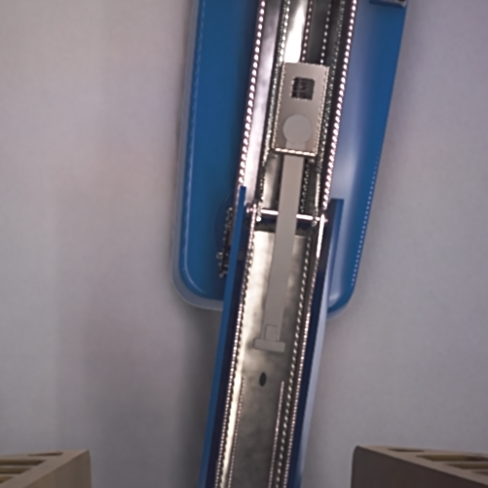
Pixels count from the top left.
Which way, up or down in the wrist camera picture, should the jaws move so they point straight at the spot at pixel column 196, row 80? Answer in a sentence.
Go up to aim at the spot at pixel column 196, row 80.
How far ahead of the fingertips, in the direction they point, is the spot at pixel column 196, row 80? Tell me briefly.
2.7 inches or so.
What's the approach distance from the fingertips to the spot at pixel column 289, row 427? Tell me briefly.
Looks like 1.3 inches.
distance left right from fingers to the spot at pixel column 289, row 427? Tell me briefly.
0.7 inches to the right, roughly.
